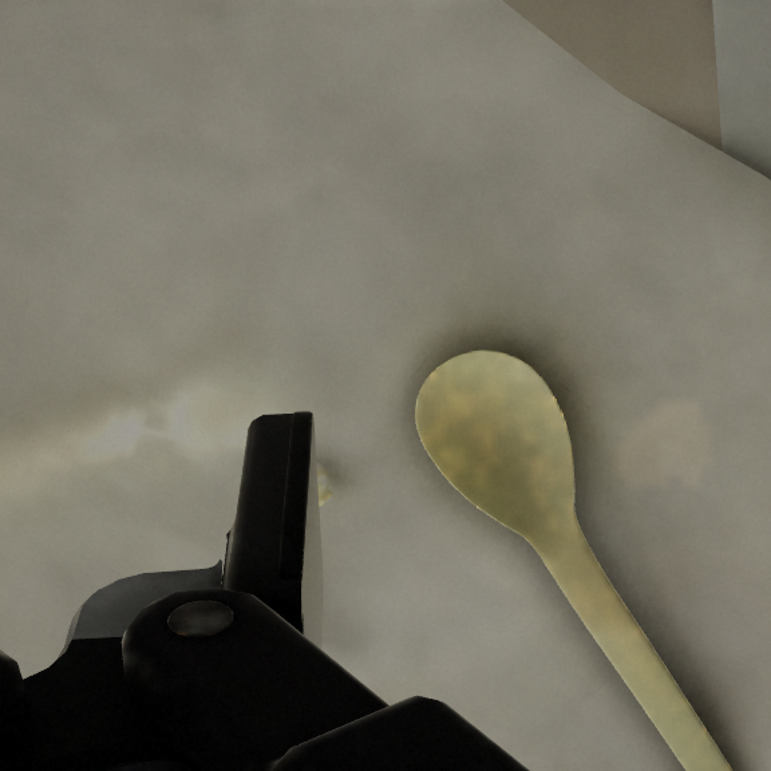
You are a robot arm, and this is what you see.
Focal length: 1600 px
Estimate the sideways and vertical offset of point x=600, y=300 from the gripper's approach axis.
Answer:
2.4 cm to the right, 6.4 cm down.
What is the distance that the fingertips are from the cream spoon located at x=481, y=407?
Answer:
22.9 cm.
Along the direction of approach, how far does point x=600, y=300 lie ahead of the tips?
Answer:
21.6 cm.
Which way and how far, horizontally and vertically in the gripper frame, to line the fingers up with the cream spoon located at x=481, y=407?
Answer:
0.5 cm to the left, 9.1 cm down.
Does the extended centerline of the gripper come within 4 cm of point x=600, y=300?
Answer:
No.
